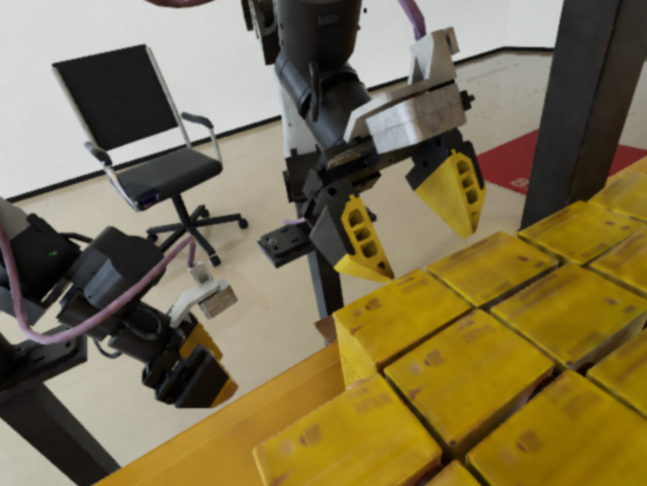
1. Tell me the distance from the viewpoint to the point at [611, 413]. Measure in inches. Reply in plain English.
I'd estimate 5.6 inches.
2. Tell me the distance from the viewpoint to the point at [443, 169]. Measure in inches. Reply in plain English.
I'd estimate 10.8 inches.
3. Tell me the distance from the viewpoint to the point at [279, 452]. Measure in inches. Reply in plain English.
I'd estimate 5.8 inches.
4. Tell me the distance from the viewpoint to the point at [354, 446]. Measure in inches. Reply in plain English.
I'd estimate 5.7 inches.
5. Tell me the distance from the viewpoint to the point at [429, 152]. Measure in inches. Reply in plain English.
I'd estimate 11.0 inches.
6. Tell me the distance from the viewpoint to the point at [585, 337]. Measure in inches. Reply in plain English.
I'd estimate 6.7 inches.
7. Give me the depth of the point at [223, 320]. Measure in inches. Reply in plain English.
54.8 inches, roughly.
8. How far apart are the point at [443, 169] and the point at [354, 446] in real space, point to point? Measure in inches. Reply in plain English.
Roughly 8.0 inches in a straight line.
